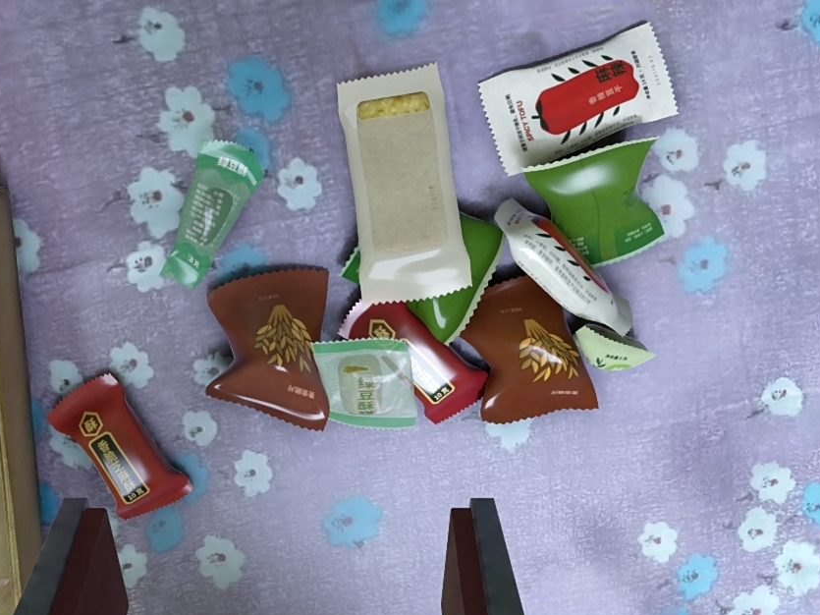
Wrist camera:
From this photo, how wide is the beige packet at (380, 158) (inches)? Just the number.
1.6
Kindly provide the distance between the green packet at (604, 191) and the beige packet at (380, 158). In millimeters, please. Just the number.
90
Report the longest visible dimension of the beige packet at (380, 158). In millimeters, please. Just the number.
93
